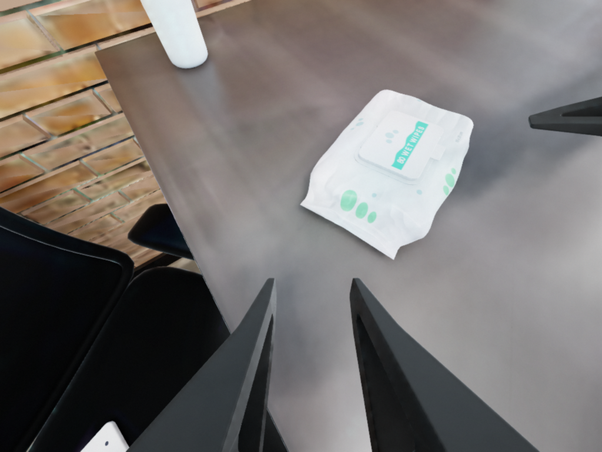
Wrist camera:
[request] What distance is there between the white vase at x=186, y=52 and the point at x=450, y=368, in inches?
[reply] 20 in
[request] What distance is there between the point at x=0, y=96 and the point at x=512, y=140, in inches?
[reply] 31 in
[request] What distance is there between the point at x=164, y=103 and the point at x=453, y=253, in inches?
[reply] 17 in
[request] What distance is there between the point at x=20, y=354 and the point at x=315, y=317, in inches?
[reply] 23 in
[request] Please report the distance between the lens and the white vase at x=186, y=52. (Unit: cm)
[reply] 36 cm
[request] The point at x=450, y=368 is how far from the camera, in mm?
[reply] 192 mm
